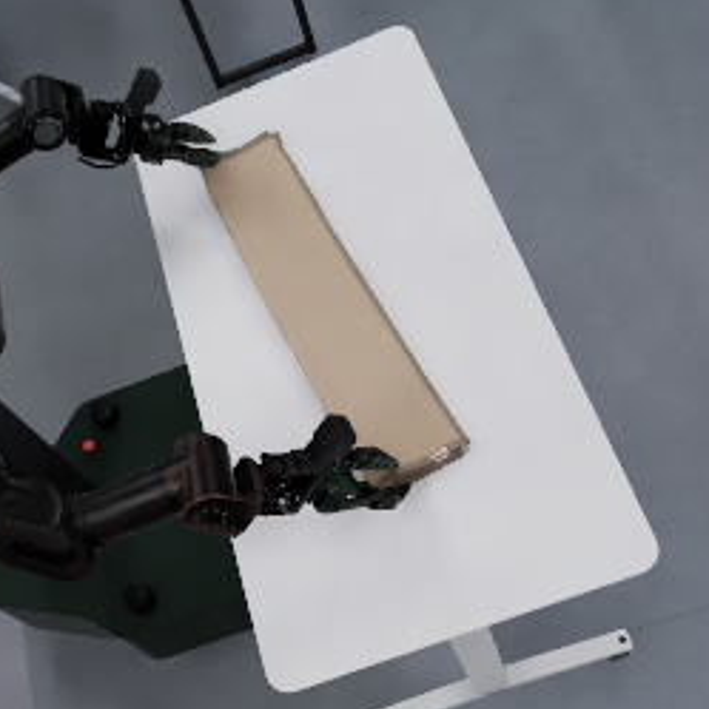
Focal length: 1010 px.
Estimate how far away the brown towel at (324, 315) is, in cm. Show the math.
True size ≈ 17.4 cm
Opposite edges: (285, 340), (369, 288)
Size in pixels = √((369 − 285)² + (340 − 288)²) = 99 px
Distance from the camera = focal length × true size / size in pixels = 1010 × 17.4 / 99 = 177.5 cm
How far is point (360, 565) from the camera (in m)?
1.544
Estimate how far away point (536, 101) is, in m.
2.835
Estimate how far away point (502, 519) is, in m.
1.511
